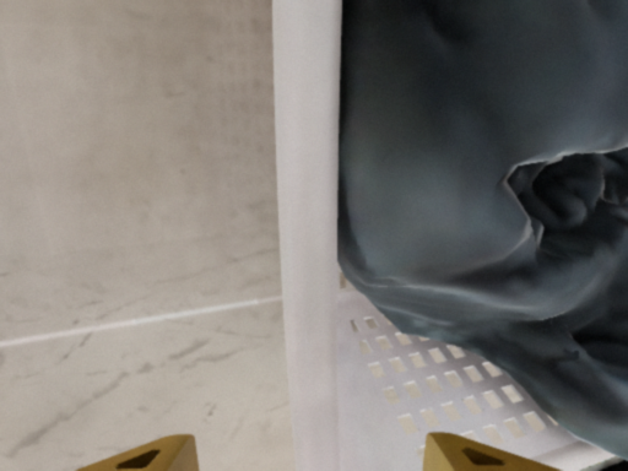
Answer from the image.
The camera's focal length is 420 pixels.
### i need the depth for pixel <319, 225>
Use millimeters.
Approximately 97 millimeters.

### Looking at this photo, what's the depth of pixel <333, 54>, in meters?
Approximately 0.085 meters.

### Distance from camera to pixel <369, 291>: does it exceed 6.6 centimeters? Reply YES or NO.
YES.

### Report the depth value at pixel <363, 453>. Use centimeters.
Approximately 16.1 centimeters.

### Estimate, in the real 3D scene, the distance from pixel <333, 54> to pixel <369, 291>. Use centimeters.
Approximately 9.2 centimeters.

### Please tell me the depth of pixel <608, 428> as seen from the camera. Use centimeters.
Approximately 15.5 centimeters.

